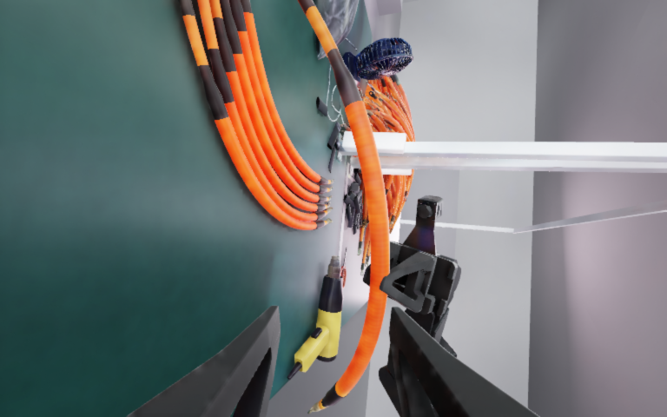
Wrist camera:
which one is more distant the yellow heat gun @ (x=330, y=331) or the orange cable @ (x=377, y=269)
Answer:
The yellow heat gun
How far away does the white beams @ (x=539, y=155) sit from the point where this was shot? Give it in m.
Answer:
0.619m
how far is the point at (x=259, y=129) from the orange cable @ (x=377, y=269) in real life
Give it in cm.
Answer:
27.2cm
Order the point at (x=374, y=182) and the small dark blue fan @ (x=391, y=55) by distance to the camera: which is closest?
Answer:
The point at (x=374, y=182)
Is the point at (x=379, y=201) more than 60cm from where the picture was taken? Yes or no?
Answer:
No
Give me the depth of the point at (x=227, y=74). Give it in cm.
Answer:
32.6cm
